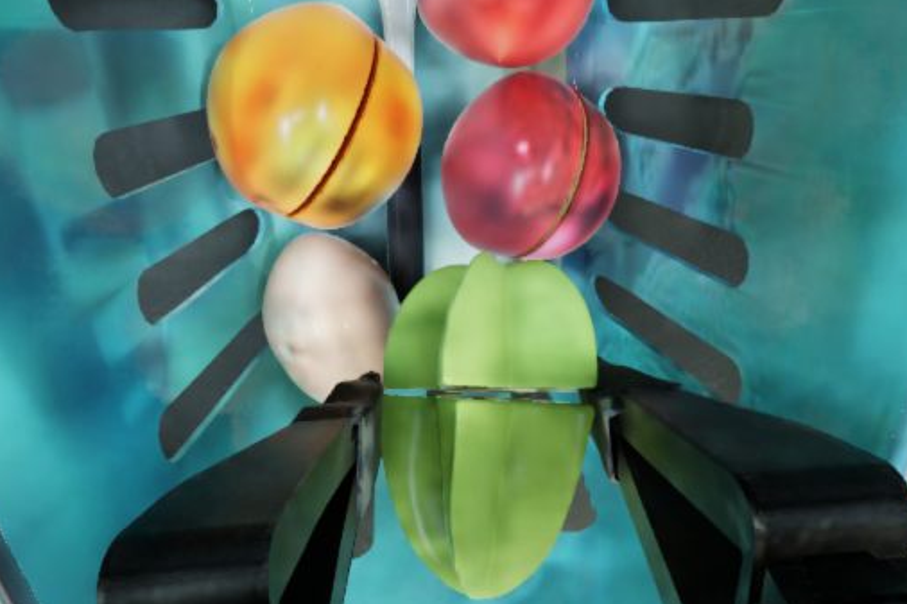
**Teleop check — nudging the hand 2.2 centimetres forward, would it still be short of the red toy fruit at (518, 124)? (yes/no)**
Yes.

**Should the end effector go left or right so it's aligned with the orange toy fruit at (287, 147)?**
Left.

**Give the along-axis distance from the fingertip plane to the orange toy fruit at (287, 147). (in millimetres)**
22 millimetres.

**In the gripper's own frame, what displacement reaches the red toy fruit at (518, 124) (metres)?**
0.014 metres to the right, 0.056 metres up and 0.036 metres forward.

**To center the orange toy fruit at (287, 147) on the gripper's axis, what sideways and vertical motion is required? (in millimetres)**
45 millimetres to the left and 54 millimetres up.

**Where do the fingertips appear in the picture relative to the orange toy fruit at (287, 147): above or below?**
Below.

